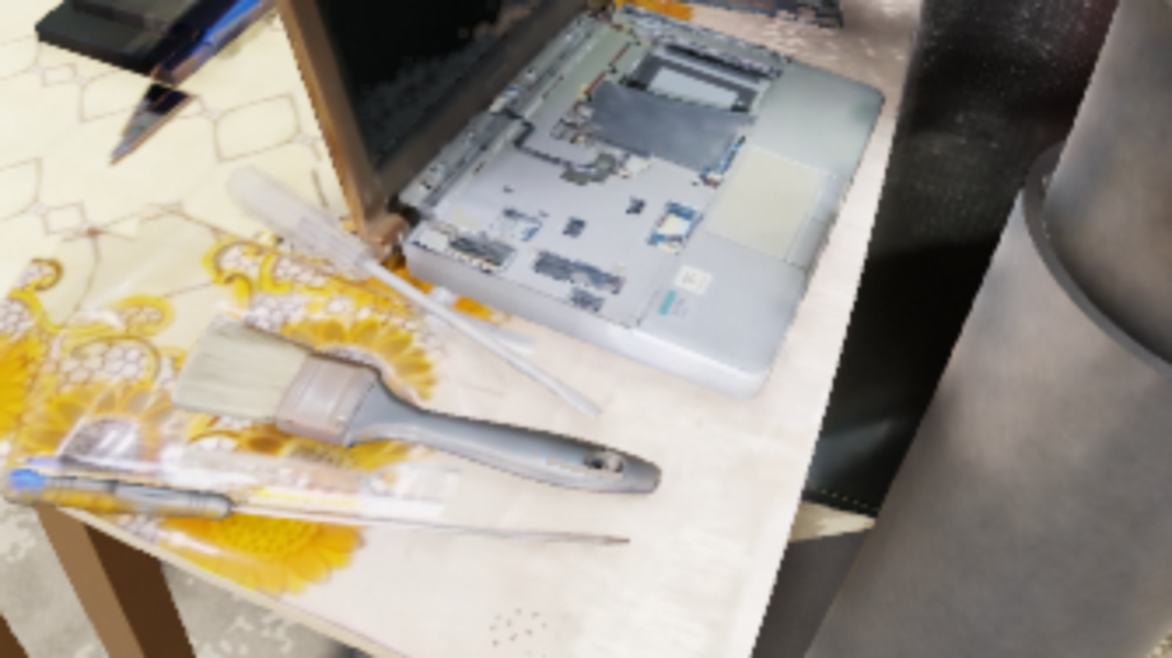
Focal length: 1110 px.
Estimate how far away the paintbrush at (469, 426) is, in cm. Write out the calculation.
Physical span ≈ 20.3 cm
Opposite edges: (186, 358), (660, 472)
Apparent span = √((660 − 186)² + (472 − 358)²) = 488 px
Depth = focal length × physical span / apparent span = 1110 × 20.3 / 488 = 46.2 cm
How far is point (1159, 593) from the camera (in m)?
0.367
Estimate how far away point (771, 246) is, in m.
0.502
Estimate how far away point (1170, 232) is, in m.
0.296
